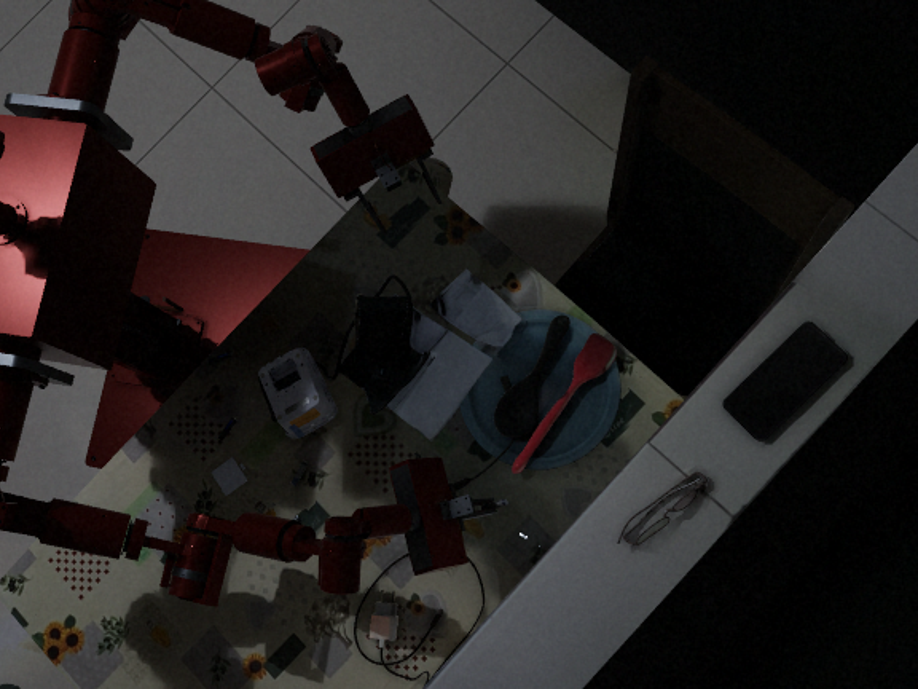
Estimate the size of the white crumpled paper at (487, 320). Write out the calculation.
Physical span ~ 14.3 cm
Edges: (447, 286), (509, 339)
Apparent span = sqrt((509 - 447)**2 + (339 - 286)**2) = 82 px
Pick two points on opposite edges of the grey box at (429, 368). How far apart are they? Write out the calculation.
Physical span ~ 15.8 cm
Edges: (398, 416), (452, 333)
Apparent span = sqrt((452 - 398)**2 + (416 - 333)**2) = 99 px
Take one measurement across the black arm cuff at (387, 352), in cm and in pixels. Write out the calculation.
Physical span ~ 20.1 cm
Edges: (374, 414), (399, 296)
Apparent span = sqrt((399 - 374)**2 + (414 - 296)**2) = 121 px
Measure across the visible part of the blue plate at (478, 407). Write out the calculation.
Physical span ~ 16.6 cm
Edges: (475, 342), (556, 401)
Apparent span = sqrt((556 - 475)**2 + (401 - 342)**2) = 100 px
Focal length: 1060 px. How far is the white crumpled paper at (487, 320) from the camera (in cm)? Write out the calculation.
Distance = focal length * physical span / apparent span = 1060 * 14.3 / 82 = 184.9 cm
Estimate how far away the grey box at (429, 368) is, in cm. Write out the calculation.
Distance = focal length * physical span / apparent span = 1060 * 15.8 / 99 = 169.2 cm
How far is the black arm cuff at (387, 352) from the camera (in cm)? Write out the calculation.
Distance = focal length * physical span / apparent span = 1060 * 20.1 / 121 = 176.1 cm
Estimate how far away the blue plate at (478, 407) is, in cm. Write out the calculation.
Distance = focal length * physical span / apparent span = 1060 * 16.6 / 100 = 176.0 cm
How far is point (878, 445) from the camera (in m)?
2.38
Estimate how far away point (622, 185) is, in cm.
196.3
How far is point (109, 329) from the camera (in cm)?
158.6
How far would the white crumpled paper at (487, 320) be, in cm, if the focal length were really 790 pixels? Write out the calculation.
Distance = focal length * physical span / apparent span = 790 * 14.3 / 82 = 137.8 cm
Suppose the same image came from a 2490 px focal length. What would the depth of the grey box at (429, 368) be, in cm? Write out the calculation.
Distance = focal length * physical span / apparent span = 2490 * 15.8 / 99 = 397.4 cm
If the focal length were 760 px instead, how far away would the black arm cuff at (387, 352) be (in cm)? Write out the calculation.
Distance = focal length * physical span / apparent span = 760 * 20.1 / 121 = 126.2 cm
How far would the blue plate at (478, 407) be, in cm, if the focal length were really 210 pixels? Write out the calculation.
Distance = focal length * physical span / apparent span = 210 * 16.6 / 100 = 34.9 cm
